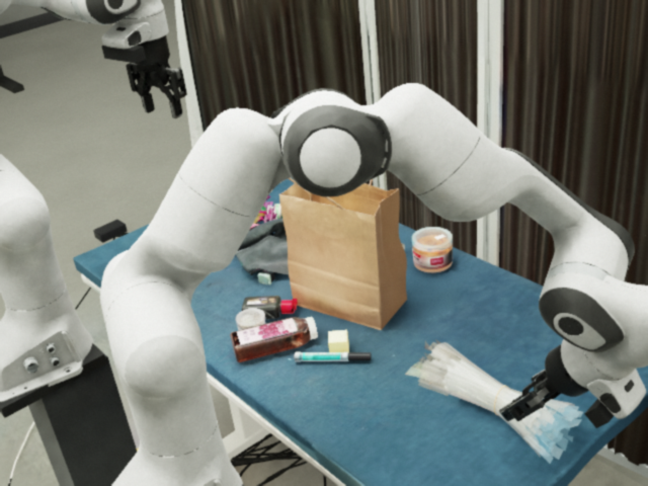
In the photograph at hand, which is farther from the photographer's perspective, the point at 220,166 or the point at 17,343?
the point at 17,343

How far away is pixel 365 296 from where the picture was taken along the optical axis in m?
1.52

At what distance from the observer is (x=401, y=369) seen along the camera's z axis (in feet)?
4.76

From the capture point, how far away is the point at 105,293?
3.487ft

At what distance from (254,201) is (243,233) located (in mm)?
46

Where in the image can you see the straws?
(460, 383)

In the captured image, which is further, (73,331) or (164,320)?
(73,331)

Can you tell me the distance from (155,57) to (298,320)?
22.95 inches

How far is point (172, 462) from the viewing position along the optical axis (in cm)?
111.7

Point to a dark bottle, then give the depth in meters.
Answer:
(242,345), 1.493 meters

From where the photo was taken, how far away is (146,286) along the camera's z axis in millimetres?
1027

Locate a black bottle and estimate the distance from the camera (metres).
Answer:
[273,304], 1.603 metres

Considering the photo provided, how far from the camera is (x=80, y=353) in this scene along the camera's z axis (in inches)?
60.17

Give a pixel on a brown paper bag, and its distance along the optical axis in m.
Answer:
(335,273), 1.541 m

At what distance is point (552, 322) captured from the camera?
1053 mm

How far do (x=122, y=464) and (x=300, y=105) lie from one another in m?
1.03

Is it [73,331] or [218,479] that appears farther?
[73,331]

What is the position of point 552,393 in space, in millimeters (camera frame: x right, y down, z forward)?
(328, 216, 1178)

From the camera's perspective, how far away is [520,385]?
1386mm

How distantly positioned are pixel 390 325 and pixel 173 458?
1.878 feet

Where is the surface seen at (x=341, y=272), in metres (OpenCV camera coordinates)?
(0.033, 0.056, 1.530)
